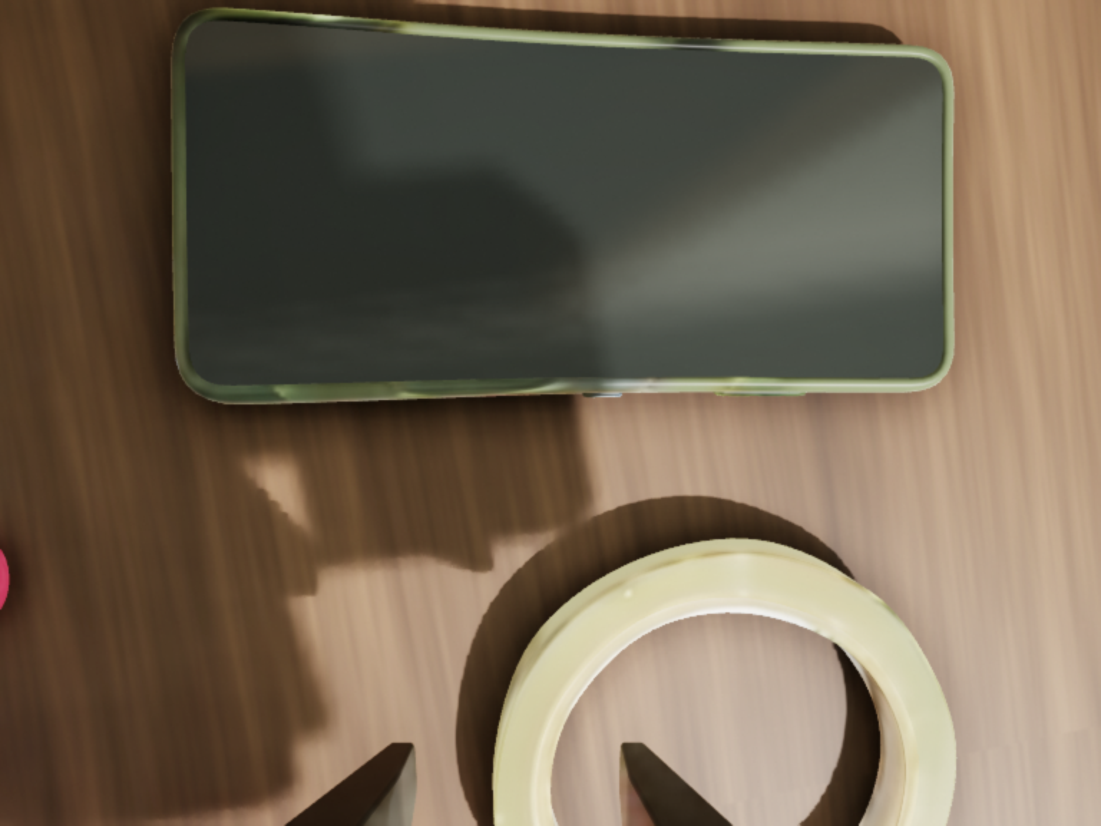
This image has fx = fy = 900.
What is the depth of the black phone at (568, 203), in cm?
18.9
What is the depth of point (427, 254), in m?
0.183
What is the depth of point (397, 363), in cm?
18.3
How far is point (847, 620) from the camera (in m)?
0.194
